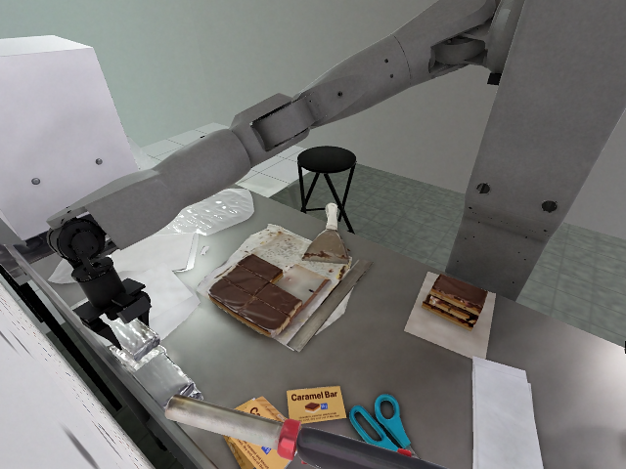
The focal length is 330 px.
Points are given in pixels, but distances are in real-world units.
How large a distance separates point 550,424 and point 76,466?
71.2cm

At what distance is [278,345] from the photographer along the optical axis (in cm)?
66.7

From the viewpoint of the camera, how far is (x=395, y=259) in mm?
871

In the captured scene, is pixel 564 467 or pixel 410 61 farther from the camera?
pixel 410 61

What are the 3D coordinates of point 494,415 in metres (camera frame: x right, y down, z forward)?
(0.305, 0.305, 0.549)

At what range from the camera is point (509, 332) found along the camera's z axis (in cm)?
68.4

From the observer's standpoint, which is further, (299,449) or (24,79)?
(24,79)

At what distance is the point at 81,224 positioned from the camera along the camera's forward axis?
511 millimetres

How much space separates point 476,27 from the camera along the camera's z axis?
0.627m

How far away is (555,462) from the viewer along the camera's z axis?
19.61 inches

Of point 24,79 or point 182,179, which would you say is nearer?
point 182,179

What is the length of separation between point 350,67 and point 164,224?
0.473 m

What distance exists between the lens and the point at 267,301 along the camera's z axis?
0.727 metres

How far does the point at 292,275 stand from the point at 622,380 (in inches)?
26.75

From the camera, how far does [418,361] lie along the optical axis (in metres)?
0.635

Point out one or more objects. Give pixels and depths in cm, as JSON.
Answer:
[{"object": "baking paper", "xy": [296, 271], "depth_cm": 83.8}, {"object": "spatula", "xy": [335, 252], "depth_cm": 88.8}, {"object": "paper strip", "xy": [501, 401], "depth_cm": 56.8}, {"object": "white wrapping sheet", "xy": [471, 344], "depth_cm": 66.1}, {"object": "yellow caramel bar sleeve", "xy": [312, 407], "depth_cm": 54.2}]

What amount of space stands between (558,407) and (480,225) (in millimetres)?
393

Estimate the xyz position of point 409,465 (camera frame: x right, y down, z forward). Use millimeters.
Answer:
(86, 206, 291)
